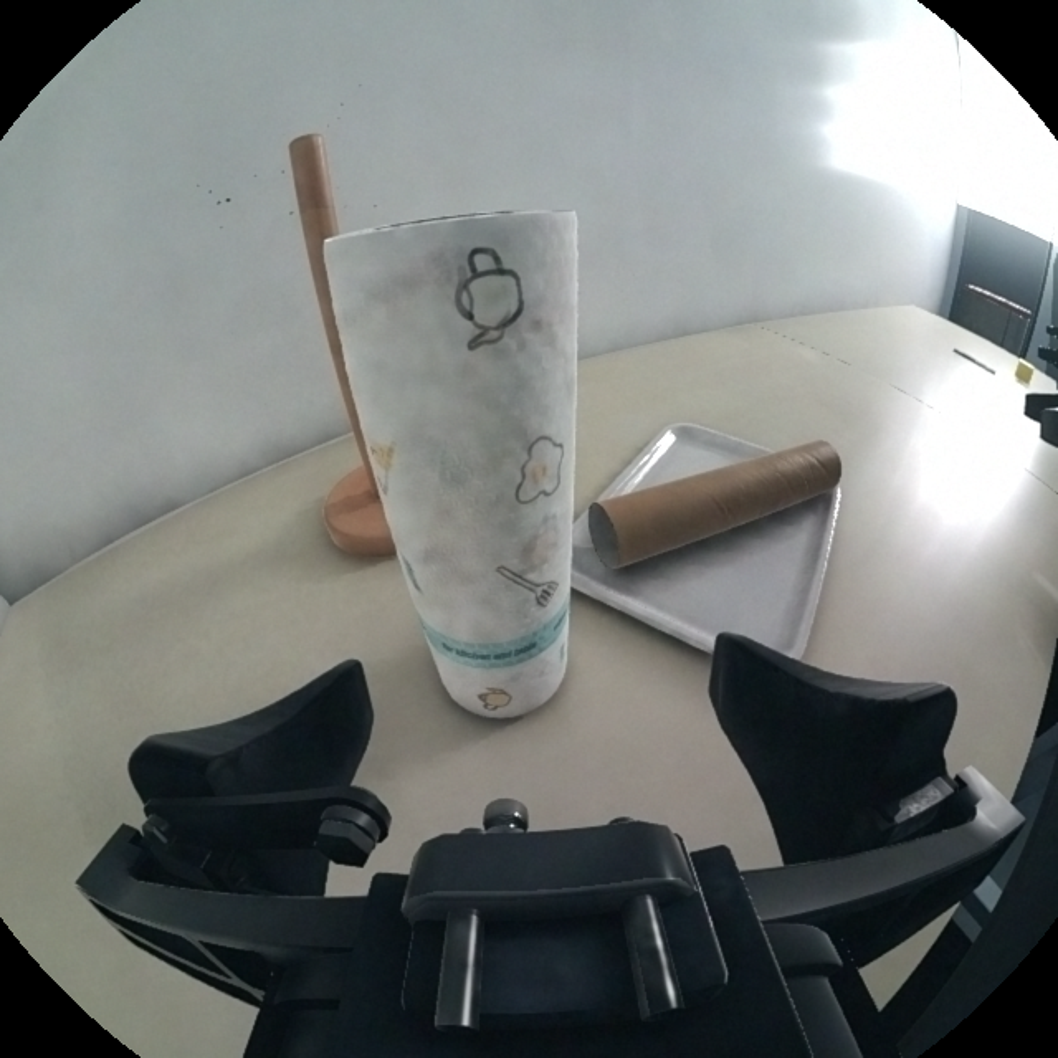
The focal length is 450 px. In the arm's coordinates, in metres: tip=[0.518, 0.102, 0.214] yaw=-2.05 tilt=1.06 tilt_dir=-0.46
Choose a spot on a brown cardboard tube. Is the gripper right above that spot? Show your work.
Brown cardboard tube: at (819, 471)
Where the gripper would land: (551, 799)
Offset right in the image ~ 0.254 m
Offset up in the image ~ 0.213 m
Image right, in the arm's axes = (cos(yaw), sin(yaw)) = (cos(-2.05), sin(-2.05)) = (-0.461, -0.887)
Image up, in the arm's axes = (-sin(yaw), cos(yaw)) = (0.887, -0.461)
Move = offset right * image right + offset up * image up = 0.254 * (-0.461, -0.887) + 0.213 * (0.887, -0.461) = (0.072, -0.323) m
New position = tip + move = (0.518, 0.102) + (0.072, -0.323) = (0.590, -0.221) m
Length of the move = sqrt(0.072**2 + (-0.323)**2) = 0.331 m
Lined up (within 0.02 m)? 0.331 >= 0.02, so no
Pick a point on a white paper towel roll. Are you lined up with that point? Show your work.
White paper towel roll: at (493, 354)
Where the gripper would land: (551, 799)
Offset right in the image ~ -0.004 m
Offset up in the image ~ 0.056 m
Image right, in the arm's axes = (cos(yaw), sin(yaw)) = (cos(-2.05), sin(-2.05)) = (-0.461, -0.887)
Image up, in the arm's axes = (-sin(yaw), cos(yaw)) = (0.887, -0.461)
Move = offset right * image right + offset up * image up = -0.004 * (-0.461, -0.887) + 0.056 * (0.887, -0.461) = (0.052, -0.022) m
New position = tip + move = (0.518, 0.102) + (0.052, -0.022) = (0.570, 0.080) m
Length of the move = sqrt(0.052**2 + (-0.022)**2) = 0.056 m
Lined up (within 0.02 m)? 0.056 >= 0.02, so no
